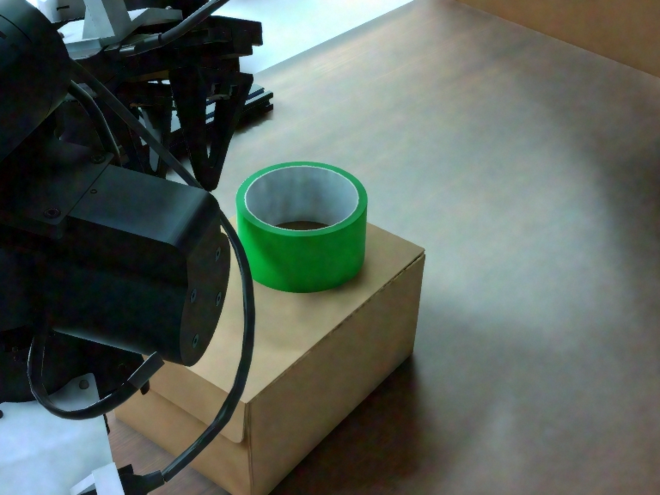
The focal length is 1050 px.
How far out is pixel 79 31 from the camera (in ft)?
1.86

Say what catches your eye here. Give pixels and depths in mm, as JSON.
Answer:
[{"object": "green tape roll", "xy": [265, 253], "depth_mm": 696}]

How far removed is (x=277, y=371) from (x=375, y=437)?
0.416ft

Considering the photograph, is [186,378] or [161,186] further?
[186,378]

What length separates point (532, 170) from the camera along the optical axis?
1019 millimetres

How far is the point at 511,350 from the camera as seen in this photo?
0.81 meters

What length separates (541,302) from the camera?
861mm

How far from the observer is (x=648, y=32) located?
1.16 meters

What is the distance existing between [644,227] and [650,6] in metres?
0.32

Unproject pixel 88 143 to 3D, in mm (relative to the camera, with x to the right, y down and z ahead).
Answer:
(-218, -94, 947)

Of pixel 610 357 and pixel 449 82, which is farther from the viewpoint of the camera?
pixel 449 82

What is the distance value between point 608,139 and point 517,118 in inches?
3.76

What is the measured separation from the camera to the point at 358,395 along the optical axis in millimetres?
758

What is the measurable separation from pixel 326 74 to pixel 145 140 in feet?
2.23

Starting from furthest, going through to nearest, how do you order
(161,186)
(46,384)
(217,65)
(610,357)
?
1. (610,357)
2. (217,65)
3. (46,384)
4. (161,186)

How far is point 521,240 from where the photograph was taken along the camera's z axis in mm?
929

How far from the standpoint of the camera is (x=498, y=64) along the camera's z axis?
119.4 centimetres

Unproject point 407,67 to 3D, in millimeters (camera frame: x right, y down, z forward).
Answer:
(88, -204, 1184)
